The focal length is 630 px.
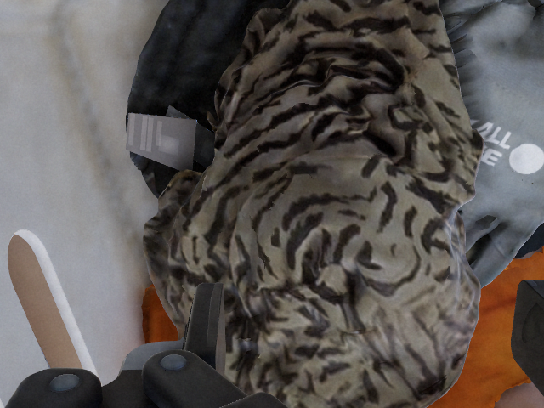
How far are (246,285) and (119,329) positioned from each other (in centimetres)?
7.7

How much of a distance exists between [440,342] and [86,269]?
0.512 feet

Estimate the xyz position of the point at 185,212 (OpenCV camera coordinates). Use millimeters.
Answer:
(-35, 3, 257)

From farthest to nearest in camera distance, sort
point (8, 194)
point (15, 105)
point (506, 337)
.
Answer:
point (506, 337) > point (15, 105) > point (8, 194)

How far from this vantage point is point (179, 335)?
0.288 metres

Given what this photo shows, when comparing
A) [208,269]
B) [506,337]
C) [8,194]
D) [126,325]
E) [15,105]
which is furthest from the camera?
[506,337]

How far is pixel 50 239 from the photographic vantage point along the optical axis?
0.816 feet

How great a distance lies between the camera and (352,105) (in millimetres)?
240

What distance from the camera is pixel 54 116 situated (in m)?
0.281

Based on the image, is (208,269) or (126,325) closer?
(208,269)

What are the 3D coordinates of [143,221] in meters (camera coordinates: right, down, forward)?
(-0.069, 0.009, 0.334)

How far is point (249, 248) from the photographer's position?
23.9 cm

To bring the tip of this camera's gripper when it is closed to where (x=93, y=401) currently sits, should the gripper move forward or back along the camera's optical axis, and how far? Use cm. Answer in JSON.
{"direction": "back", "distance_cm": 6.5}

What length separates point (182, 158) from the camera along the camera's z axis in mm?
274

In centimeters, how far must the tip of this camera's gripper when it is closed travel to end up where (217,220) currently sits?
9.7

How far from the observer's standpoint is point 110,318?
0.285 meters

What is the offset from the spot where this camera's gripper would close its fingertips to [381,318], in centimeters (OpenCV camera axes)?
(1.7, 1.8, 7.1)

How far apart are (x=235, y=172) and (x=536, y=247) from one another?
18.4 centimetres

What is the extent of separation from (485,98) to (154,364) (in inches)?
7.70

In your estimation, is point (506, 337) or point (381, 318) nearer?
point (381, 318)

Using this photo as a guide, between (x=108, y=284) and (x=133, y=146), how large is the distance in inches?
2.68

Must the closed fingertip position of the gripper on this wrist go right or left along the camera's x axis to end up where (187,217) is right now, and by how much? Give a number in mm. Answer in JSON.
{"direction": "left", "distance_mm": 59}

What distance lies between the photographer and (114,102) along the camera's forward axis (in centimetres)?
31.6

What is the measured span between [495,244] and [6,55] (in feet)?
0.753

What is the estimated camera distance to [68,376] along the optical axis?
10.9 centimetres

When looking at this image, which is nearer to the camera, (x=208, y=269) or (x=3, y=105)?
(x=3, y=105)

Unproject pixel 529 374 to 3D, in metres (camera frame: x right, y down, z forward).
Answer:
(0.062, 0.041, 0.154)
